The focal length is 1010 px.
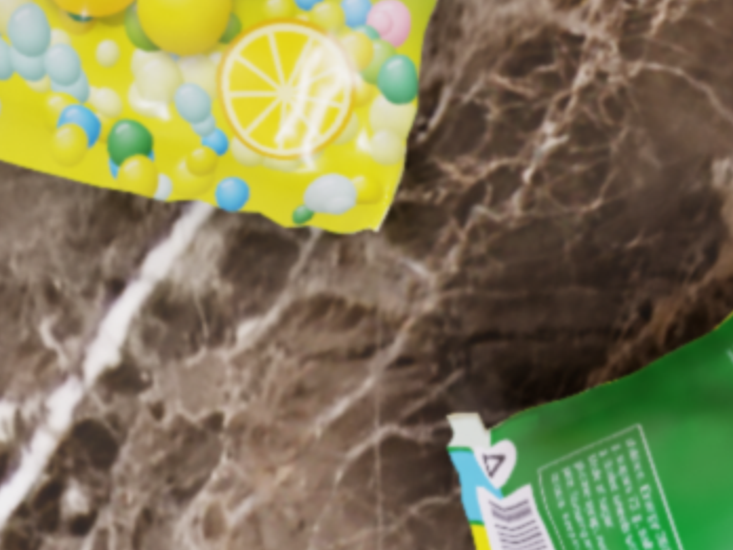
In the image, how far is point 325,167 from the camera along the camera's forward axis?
0.708 ft

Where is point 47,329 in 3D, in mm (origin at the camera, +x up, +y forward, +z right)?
(-13, 244, -76)

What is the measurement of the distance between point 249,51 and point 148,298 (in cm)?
6.8

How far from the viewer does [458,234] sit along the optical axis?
234mm

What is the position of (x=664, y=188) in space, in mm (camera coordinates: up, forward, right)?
(20, 229, 68)

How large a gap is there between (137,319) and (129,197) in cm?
2.9

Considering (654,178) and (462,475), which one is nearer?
(462,475)

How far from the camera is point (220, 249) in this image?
23.9cm

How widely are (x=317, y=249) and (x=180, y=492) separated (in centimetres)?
6.6

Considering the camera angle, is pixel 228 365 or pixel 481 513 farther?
pixel 228 365

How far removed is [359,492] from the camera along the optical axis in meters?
0.236

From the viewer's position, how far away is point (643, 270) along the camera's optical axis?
22.9cm

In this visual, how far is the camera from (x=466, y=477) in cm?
20.3

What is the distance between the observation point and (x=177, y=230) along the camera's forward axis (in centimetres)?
24.0

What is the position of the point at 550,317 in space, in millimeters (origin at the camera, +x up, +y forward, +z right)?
(-10, 231, 43)

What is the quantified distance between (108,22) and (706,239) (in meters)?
0.139

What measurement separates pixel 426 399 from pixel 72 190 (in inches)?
3.85

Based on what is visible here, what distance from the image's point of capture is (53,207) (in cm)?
24.4

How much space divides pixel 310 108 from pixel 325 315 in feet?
0.169

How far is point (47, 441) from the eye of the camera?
0.799ft
